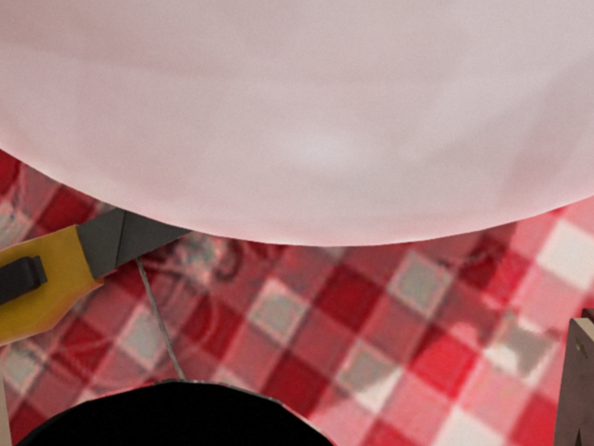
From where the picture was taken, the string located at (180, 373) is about twenty-two centimetres away.
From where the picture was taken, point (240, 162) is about nine centimetres away.
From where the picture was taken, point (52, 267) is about twenty-two centimetres away.
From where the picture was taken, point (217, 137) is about nine centimetres away.
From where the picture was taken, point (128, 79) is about eight centimetres away.
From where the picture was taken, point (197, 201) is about eleven centimetres away.
